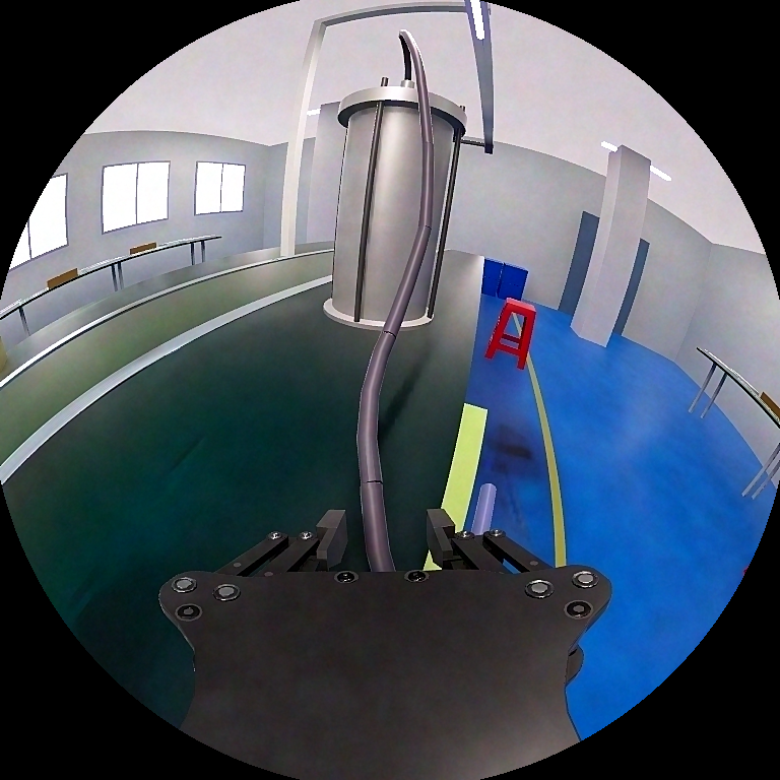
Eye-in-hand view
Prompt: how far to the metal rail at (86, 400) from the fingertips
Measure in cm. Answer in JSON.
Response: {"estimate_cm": 30.8}

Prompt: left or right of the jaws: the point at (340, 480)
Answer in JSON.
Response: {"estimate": "left"}

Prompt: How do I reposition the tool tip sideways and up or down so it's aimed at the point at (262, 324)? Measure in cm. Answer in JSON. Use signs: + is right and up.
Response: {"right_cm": -16.6, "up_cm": 16.3}

